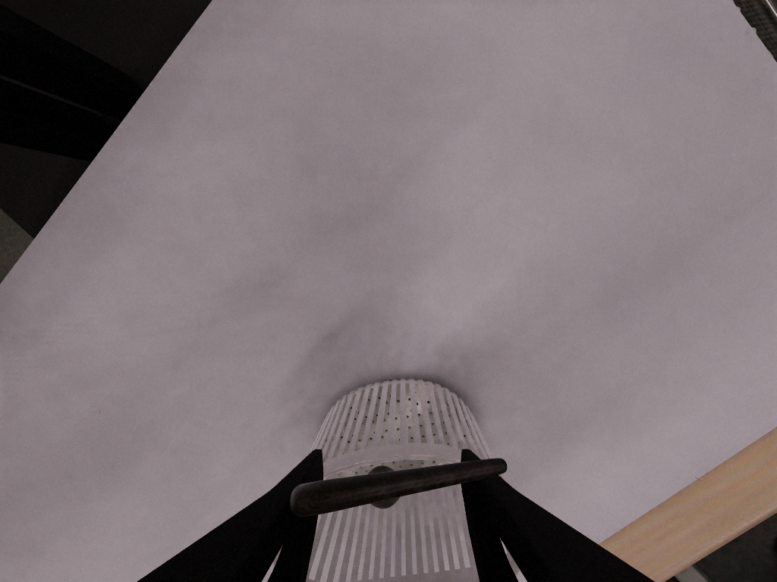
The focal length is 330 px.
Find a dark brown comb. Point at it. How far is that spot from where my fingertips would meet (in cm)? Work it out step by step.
Where the fingertips would meet: at (391, 463), depth ≈ 12.8 cm
Dark brown comb: at (387, 485), depth ≈ 6.5 cm
Forward = object depth - fingertip depth = 6.5 - 12.8 = -6.3 cm
Right of the fingertips ≈ -0.2 cm
Down from the fingertips ≈ -2.9 cm
Straight-line distance = √(forward² + right² + down²) = √((-6.3)² + (-0.2)² + (-2.9)²) = 6.9 cm
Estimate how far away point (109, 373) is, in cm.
27.0
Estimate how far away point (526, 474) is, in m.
0.270
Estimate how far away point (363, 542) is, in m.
0.290
